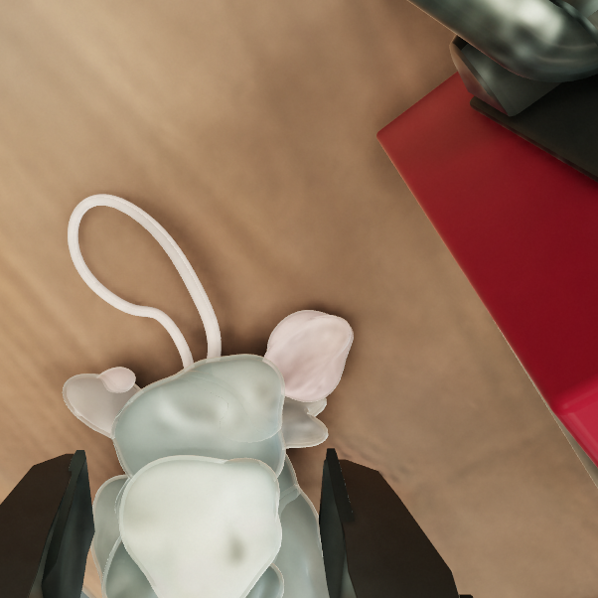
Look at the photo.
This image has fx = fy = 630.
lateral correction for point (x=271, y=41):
right
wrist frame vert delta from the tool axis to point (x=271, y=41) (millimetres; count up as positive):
+94
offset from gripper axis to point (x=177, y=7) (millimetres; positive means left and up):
[+5, +100]
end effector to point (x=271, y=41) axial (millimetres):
13
